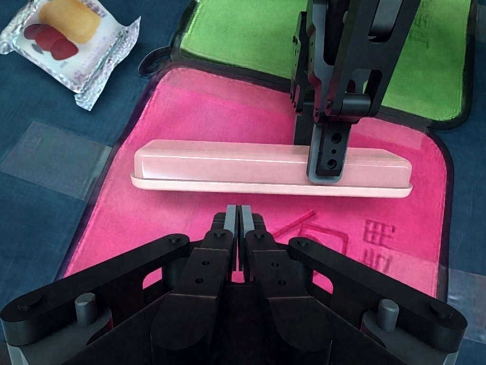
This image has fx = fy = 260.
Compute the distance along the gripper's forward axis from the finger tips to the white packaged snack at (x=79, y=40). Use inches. Roughly 4.7 inches
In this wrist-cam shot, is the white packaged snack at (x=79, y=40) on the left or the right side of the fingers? Left
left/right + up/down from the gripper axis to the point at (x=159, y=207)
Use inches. 2.6 inches left and 0.5 inches down
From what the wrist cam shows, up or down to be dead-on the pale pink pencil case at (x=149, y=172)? Up
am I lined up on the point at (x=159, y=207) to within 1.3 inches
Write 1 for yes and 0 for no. 0
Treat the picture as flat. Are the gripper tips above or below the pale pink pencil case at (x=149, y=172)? Below
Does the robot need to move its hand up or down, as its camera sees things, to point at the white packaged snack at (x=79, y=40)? Up
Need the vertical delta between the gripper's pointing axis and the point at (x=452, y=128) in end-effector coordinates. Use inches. 2.0 inches up
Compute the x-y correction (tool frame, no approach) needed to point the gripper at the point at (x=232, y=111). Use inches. 0.2 inches left and 2.6 inches up
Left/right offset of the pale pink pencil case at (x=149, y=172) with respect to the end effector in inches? 2.3 inches left
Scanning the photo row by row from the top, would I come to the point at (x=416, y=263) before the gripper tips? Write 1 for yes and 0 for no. 0
